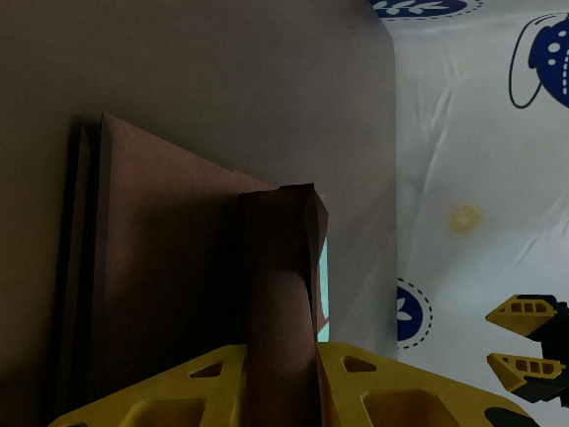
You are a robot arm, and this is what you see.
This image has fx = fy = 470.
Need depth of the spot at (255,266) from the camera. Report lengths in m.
about 0.142 m
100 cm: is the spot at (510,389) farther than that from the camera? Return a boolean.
false
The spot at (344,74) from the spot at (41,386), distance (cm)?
about 32.9 cm
